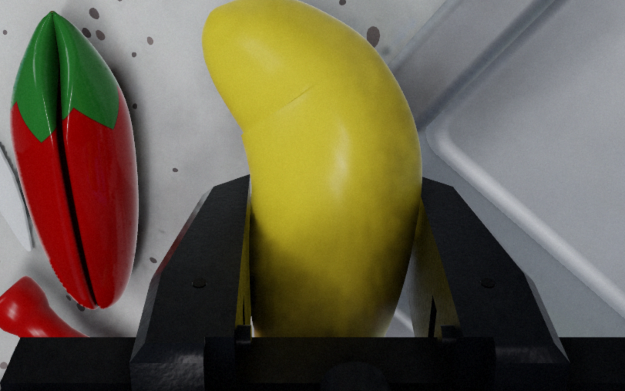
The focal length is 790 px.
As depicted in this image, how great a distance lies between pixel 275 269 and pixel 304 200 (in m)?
0.016

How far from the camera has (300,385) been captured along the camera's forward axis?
0.375 ft

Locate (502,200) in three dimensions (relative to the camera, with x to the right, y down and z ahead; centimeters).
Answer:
(6.3, 0.1, 26.0)

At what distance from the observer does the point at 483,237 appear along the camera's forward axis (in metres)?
0.131

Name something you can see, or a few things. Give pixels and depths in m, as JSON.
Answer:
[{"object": "red chili pepper", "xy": [56, 146], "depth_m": 0.185}, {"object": "red sauce bottle", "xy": [29, 306], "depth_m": 0.228}, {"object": "yellow banana", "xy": [335, 171], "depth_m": 0.126}]

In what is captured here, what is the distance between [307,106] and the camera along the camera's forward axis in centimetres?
12.6

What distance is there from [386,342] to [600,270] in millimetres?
163

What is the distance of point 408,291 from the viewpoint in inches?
6.25

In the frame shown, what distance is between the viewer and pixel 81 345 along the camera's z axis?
12.0 centimetres

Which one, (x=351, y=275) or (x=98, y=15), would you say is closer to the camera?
(x=351, y=275)

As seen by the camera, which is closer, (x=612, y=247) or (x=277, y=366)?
(x=277, y=366)

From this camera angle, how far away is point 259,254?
14.0cm

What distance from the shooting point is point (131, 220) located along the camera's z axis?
0.209m

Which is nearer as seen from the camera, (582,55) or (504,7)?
(504,7)

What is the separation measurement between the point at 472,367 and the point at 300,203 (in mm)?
38

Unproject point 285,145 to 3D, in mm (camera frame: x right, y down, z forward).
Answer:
(-4, -8, 128)

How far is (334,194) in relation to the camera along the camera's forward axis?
12.8cm

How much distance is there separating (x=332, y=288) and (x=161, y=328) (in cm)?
3.7
